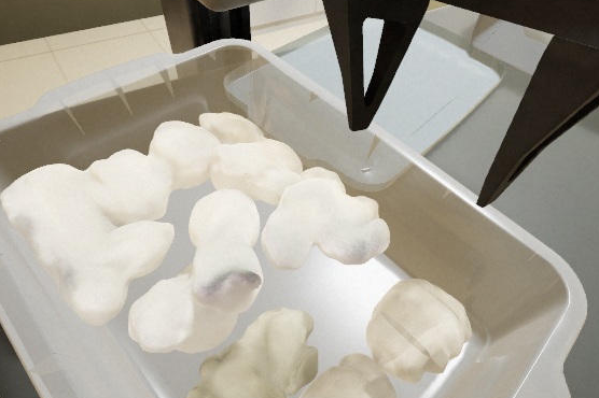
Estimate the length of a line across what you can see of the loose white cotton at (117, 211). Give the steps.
Physical size ≈ 16.9 cm
Edges: (41, 265), (219, 140)
Size in the image = √((219 - 41)² + (265 - 140)²) = 218 px
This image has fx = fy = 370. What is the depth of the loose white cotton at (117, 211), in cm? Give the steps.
Distance from the camera = focal length × physical size / size in the image = 370 × 16.9 / 218 = 28.7 cm
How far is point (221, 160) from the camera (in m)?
0.33
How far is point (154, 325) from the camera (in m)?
0.24
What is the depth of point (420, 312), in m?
0.29
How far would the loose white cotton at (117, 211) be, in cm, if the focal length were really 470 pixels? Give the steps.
Distance from the camera = focal length × physical size / size in the image = 470 × 16.9 / 218 = 36.4 cm
